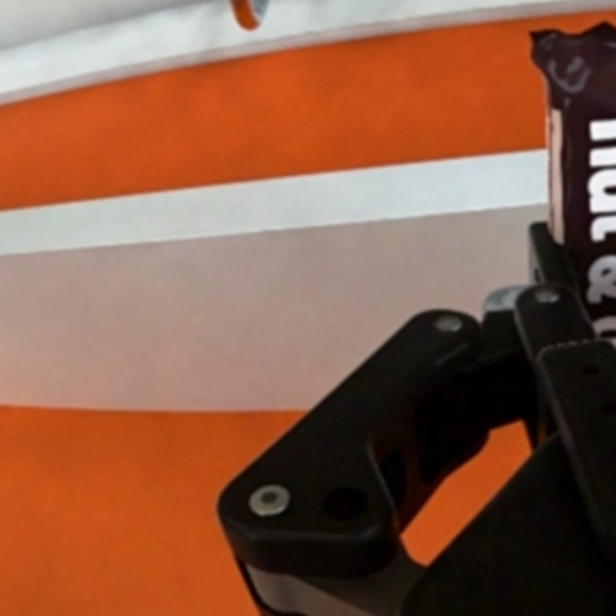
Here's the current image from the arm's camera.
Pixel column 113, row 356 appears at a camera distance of 404 millimeters.
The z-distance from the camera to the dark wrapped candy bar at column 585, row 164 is 128 millimeters.
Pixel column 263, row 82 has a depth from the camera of 655 millimeters.
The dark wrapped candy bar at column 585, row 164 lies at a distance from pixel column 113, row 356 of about 331 millimeters.
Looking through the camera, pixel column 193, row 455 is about 456 millimeters away.
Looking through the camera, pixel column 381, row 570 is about 84 millimeters away.
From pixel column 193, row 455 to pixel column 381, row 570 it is 388 millimeters.
